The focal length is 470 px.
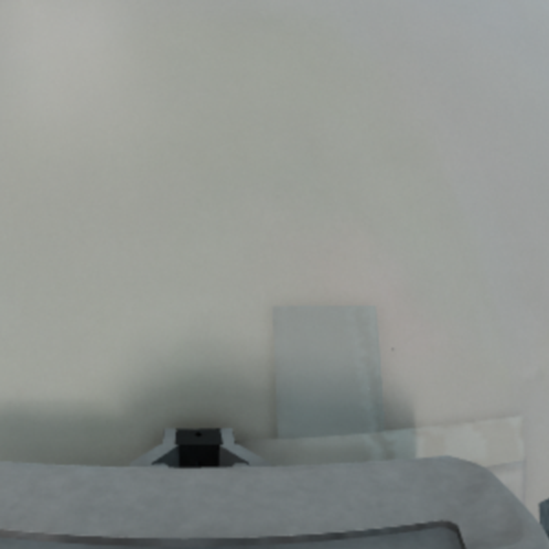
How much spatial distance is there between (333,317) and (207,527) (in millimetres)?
127

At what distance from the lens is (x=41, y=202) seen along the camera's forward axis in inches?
8.39

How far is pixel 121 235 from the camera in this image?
0.215 m

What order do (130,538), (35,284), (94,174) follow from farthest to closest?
1. (94,174)
2. (35,284)
3. (130,538)

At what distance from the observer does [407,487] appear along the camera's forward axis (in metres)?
0.134

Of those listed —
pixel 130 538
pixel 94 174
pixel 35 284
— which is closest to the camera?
pixel 130 538

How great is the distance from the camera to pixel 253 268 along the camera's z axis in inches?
8.72

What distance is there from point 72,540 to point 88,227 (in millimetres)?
152

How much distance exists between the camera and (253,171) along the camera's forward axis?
23.7 cm

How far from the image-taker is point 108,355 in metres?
0.197

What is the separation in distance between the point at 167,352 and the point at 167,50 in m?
0.176

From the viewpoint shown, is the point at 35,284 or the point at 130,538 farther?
the point at 35,284

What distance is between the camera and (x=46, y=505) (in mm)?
108

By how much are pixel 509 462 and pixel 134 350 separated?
200mm

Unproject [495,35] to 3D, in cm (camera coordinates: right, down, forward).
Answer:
(17.8, -18.9, 31.5)

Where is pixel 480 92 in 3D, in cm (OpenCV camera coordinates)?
(14.3, -12.6, 28.9)

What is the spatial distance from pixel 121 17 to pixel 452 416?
296 millimetres

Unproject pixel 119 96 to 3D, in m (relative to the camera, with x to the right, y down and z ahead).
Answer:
(-0.080, -0.101, 0.239)

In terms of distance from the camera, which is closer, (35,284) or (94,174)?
(35,284)

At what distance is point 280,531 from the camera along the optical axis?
0.363 feet

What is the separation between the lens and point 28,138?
222 mm

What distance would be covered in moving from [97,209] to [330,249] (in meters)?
0.115
